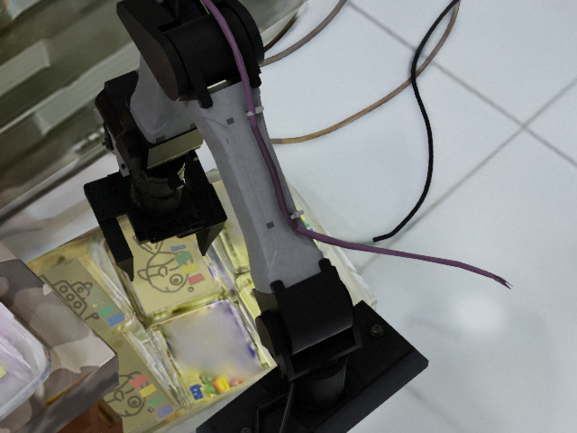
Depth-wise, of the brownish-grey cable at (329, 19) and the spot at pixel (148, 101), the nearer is the spot at pixel (148, 101).
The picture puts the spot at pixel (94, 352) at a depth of one hundred eighty-seven centimetres.
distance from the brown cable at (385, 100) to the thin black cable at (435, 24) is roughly fourteen centimetres
